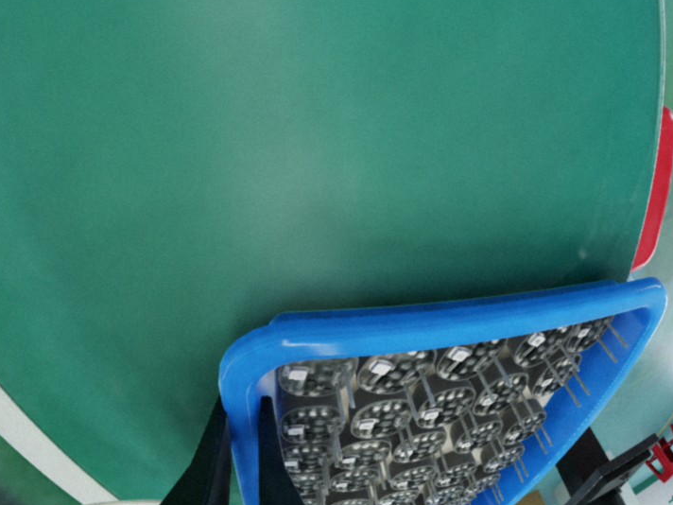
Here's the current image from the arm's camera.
Find the depth of point [595, 415].
16.3cm
For this image, determine the depth of point [23, 95].
7.4cm
please estimate depth for point [553, 208]
12.2cm
distance from camera to point [437, 75]?
9.2cm
what depth is point [482, 119] at
10.1cm
How far back from the lens is point [214, 427]?
10.0cm
Give the depth of point [181, 128] relative to the camera.
8.9cm
